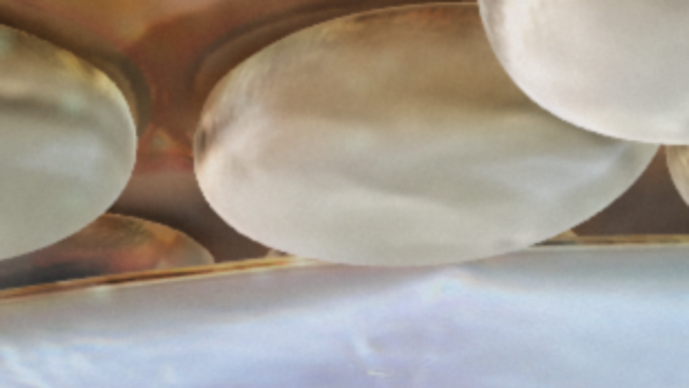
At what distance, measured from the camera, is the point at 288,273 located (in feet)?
1.015

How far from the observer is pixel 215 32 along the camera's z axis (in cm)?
23.8

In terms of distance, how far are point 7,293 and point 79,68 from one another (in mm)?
92

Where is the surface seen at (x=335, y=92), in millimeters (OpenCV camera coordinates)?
(-2, -19, 225)

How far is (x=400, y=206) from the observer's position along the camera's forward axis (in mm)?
243

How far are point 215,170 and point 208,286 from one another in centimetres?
6.9

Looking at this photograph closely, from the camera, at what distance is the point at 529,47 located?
0.184 meters

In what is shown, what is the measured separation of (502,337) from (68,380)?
0.128 metres

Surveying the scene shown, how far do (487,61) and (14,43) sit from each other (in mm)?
90

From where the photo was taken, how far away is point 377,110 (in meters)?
0.224

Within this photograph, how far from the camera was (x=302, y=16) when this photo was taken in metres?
0.234

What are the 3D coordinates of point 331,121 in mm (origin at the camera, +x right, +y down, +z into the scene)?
(-3, -14, 226)

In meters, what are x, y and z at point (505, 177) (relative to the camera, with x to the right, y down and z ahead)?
(0.031, -0.003, 0.237)

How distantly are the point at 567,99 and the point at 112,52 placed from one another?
98 millimetres

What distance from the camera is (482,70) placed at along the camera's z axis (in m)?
0.222

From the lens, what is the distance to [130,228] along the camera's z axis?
0.332 meters

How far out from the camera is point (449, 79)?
22.2 cm
